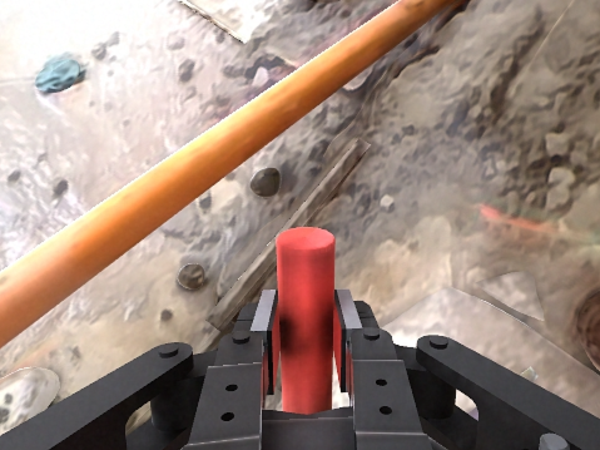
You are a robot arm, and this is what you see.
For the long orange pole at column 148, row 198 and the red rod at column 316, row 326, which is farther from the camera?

The long orange pole is farther.

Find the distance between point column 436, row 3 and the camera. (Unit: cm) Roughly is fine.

Roughly 98 centimeters from the viewpoint.

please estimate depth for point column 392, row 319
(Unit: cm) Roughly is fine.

It's about 65 centimeters away.

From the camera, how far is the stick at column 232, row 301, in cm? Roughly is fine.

Its depth is about 75 centimeters.

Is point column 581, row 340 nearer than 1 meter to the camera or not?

Yes

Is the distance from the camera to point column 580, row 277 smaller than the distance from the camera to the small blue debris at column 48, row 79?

Yes

